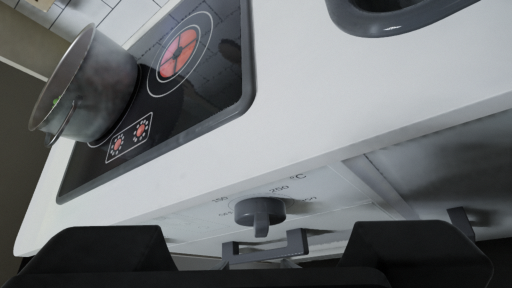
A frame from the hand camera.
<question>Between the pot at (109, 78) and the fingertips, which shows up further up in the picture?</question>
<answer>The pot at (109, 78)</answer>
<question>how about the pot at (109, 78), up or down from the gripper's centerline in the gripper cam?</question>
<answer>Up</answer>
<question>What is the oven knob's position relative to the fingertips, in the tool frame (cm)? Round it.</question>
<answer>Right by 1cm / up by 1cm / forward by 4cm</answer>
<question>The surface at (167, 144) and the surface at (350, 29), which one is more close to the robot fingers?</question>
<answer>The surface at (167, 144)</answer>
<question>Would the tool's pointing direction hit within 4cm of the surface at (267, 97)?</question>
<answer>No</answer>
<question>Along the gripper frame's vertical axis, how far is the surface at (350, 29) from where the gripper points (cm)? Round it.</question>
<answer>Up by 13cm</answer>
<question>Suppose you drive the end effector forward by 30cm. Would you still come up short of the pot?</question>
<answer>No</answer>
